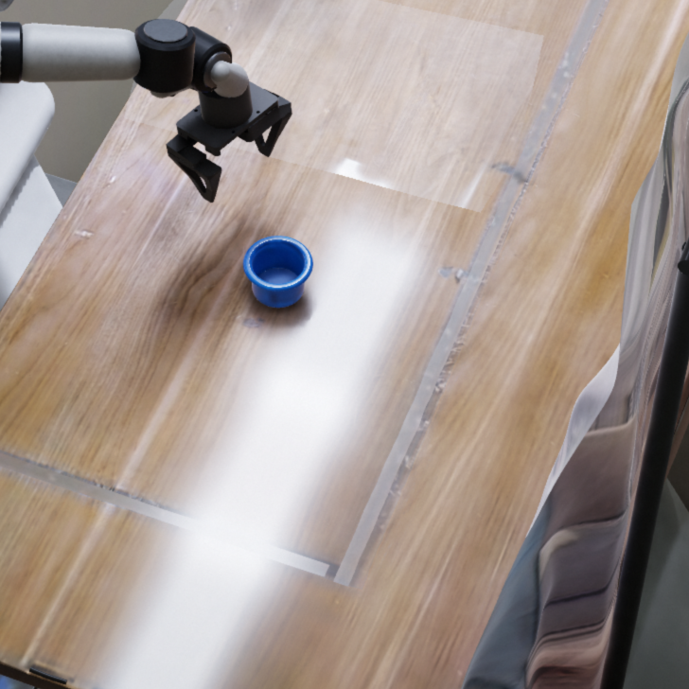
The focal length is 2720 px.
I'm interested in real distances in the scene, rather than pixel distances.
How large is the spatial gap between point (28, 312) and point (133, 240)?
0.154m

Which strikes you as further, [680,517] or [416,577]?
[680,517]

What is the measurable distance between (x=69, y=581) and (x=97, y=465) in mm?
148

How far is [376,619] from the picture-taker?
282.0cm

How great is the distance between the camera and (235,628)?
9.219 ft

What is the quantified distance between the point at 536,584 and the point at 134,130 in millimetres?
1006

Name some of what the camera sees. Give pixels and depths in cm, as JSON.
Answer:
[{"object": "blue container", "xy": [273, 281], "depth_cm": 307.6}]

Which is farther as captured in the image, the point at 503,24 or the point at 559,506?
the point at 503,24

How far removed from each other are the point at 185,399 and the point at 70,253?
0.245m

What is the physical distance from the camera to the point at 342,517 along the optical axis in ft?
9.493

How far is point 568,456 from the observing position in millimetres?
2189

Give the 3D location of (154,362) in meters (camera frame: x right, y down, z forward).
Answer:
(-0.210, 0.019, 3.010)

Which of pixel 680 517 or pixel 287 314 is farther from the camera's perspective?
pixel 680 517

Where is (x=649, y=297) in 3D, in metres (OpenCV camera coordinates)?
(0.249, -0.038, 2.224)

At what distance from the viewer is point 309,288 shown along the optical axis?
3.076 metres

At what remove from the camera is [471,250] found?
3.112 metres

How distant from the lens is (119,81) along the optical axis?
4.423 m

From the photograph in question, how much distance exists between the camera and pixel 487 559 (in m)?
2.865
